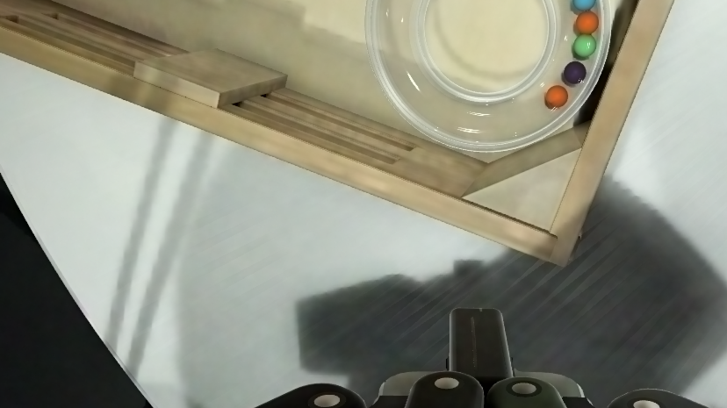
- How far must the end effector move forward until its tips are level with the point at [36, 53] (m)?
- 0.11 m
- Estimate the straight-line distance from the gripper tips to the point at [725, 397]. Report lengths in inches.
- 7 in
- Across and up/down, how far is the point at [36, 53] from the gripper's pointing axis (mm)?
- Left: 142 mm and up: 60 mm
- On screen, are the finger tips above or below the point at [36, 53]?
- Below
